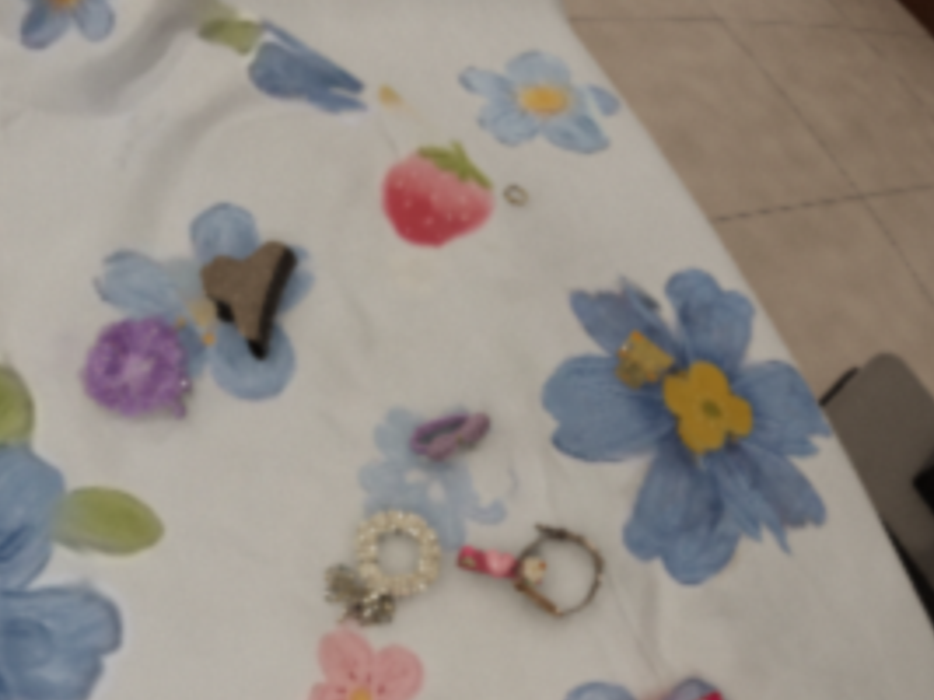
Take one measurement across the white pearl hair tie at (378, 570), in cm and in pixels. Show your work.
Actual span: about 7.9 cm
Edge pixels: (343, 606), (426, 523)
Span in pixels = sqrt((426 - 343)^2 + (606 - 523)^2) = 117 px
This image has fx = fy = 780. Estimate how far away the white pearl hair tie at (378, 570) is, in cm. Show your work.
Distance = focal length * actual span / span in pixels = 780 * 7.9 / 117 = 52.7 cm
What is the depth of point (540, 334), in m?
0.61
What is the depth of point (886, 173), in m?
1.57
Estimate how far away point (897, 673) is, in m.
0.50
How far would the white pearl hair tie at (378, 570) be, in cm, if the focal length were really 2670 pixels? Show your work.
Distance = focal length * actual span / span in pixels = 2670 * 7.9 / 117 = 180.3 cm
